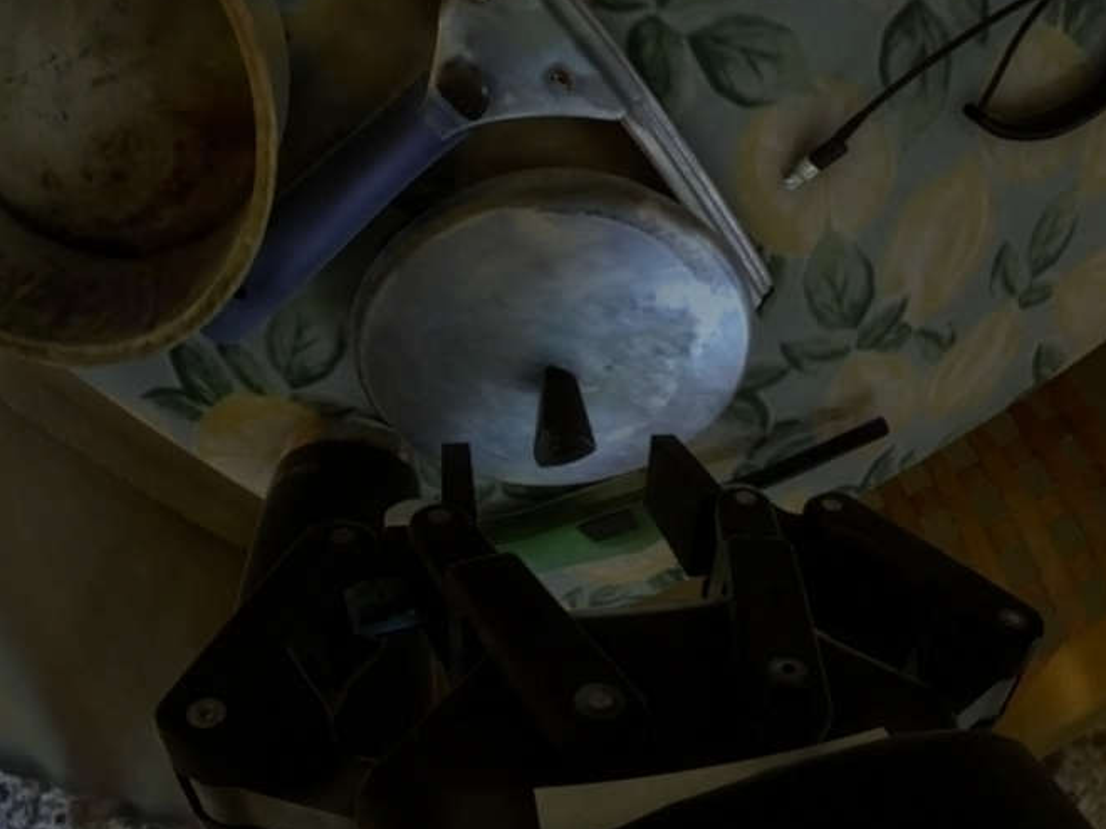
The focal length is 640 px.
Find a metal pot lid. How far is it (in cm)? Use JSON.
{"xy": [584, 281], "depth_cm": 20.7}
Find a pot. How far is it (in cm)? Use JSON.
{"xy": [136, 116], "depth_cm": 18.8}
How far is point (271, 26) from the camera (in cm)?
15.8
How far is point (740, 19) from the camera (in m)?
0.178
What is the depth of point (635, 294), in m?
0.210
